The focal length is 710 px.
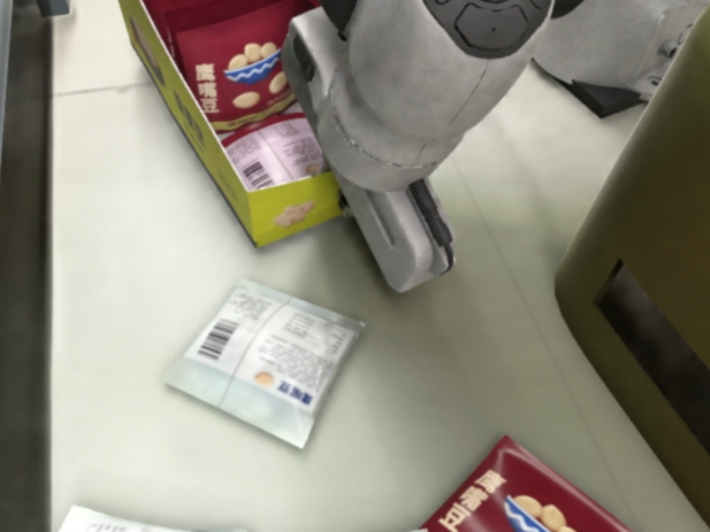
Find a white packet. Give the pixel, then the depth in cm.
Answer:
(243, 345), 51.1 cm

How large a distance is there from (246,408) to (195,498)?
0.066 metres

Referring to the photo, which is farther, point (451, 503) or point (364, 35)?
point (451, 503)

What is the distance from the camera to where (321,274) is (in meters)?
0.577

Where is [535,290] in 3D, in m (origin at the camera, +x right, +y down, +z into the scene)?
(0.146, 0.020, 0.571)

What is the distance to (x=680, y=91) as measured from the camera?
0.397 m

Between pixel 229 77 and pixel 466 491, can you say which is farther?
pixel 229 77

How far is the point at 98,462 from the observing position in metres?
0.474

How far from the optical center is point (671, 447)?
0.464 meters

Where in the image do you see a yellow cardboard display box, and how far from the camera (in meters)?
(317, 194), 0.561 meters

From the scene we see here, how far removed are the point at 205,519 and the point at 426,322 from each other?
0.698ft

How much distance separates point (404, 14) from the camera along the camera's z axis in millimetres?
318

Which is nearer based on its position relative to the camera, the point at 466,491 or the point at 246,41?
the point at 466,491

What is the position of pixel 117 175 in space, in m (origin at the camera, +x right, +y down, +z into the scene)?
(-0.211, -0.081, 0.645)

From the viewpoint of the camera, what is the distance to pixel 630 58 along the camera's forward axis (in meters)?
0.692

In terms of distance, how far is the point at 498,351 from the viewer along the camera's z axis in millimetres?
534

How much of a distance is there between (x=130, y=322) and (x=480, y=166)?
1.110 ft

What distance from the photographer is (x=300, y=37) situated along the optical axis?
1.492 ft

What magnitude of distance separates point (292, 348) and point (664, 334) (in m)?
0.287
